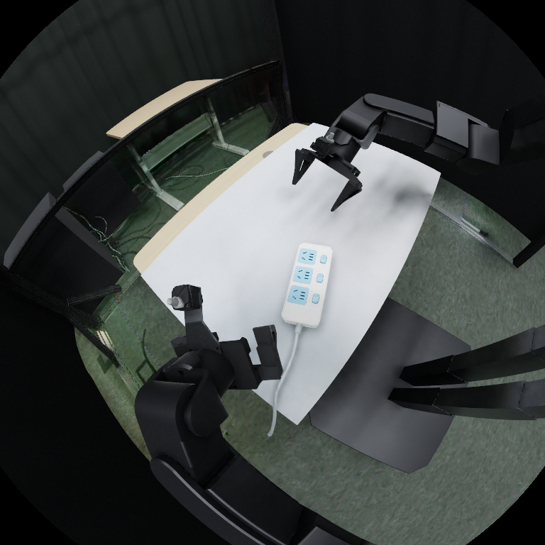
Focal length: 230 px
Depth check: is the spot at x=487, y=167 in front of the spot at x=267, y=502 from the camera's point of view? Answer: No
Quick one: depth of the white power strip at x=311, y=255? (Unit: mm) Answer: The depth is 452 millimetres.
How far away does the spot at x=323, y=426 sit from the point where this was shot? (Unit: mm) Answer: 704 millimetres.
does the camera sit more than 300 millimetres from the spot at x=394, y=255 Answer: Yes
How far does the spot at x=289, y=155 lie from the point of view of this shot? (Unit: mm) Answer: It's about 659 millimetres away.
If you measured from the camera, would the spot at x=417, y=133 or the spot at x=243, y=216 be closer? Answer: Should be the spot at x=417, y=133.
